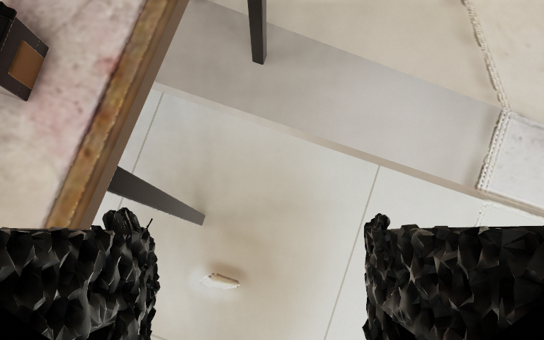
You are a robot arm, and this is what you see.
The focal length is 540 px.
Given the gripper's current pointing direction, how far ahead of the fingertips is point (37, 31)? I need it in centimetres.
17.3 cm

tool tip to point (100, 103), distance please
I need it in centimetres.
17.7 cm

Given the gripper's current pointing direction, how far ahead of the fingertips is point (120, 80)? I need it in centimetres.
16.3 cm

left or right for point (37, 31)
left

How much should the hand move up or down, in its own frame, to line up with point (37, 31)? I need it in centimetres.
3.9 cm up

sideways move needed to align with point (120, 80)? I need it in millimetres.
68 mm to the left

